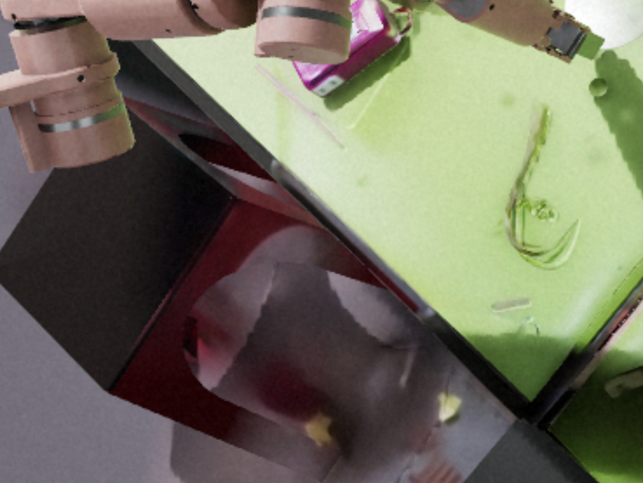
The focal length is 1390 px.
- Give me the range from the camera to pixel [291, 290].
- 7.6 ft
- Work out how far pixel [314, 442] is from the camera's viewpoint.
- 7.0 ft
- Which is at a greater distance from the camera, pixel [380, 47] or pixel [330, 405]?
- pixel [330, 405]
- Checking: how far is pixel [14, 475] from my camera right now?
- 8.4 ft
- Give me the direct distance from pixel [326, 445] to pixel [330, 405].
- 0.3 ft
- What distance separates pixel [457, 157] from the camera?
- 3.9 ft
- How far do you reckon pixel [457, 157] is from pixel [314, 442]?
- 3.3 ft
- How far does pixel [326, 445] lie from the point of view of this shot?
- 7.1 ft
